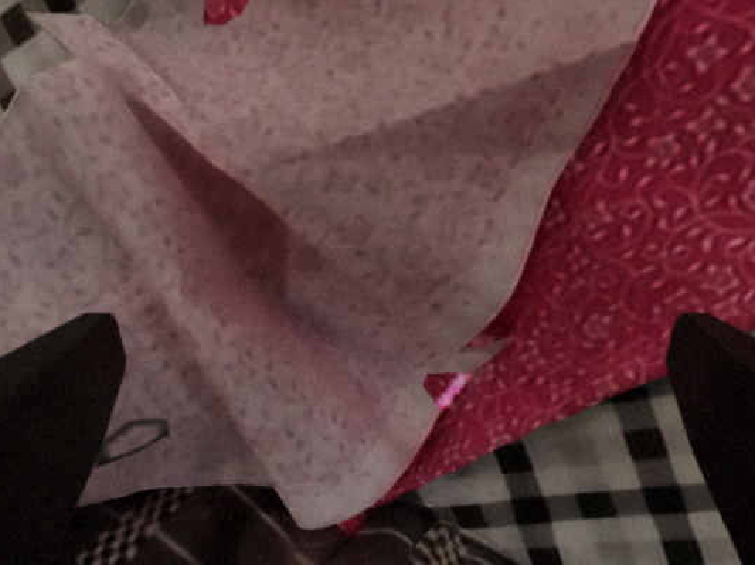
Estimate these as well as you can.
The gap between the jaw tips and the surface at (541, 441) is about 12.1 centimeters.
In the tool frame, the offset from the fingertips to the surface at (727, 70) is 7.3 centimeters right, 2.8 centimeters up and 6.2 centimeters forward.
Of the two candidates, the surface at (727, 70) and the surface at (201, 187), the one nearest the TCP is the surface at (201, 187).
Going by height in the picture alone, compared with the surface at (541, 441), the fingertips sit higher.
